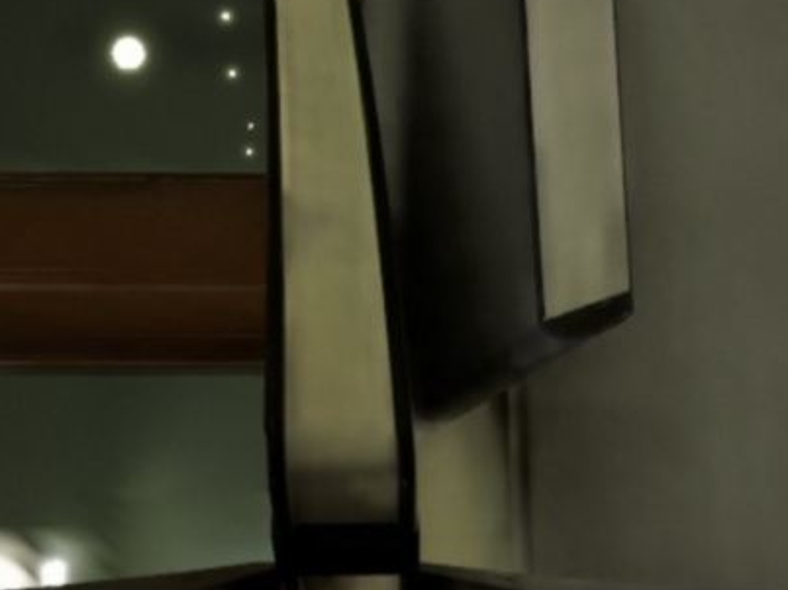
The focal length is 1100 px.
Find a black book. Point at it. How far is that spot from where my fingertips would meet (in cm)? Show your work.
Where the fingertips would meet: at (347, 585), depth ≈ 17.5 cm
Black book: at (324, 102), depth ≈ 16.8 cm
Forward = object depth − fingertip depth = 16.8 − 17.5 = -0.7 cm
Right of the fingertips ≈ -0.4 cm
Down from the fingertips ≈ -7.6 cm
Distance = √(forward² + right² + down²) = √((-0.7)² + (-0.4)² + (-7.6)²) = 7.6 cm
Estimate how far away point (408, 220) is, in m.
0.240
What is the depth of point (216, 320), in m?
0.364
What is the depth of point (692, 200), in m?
0.203
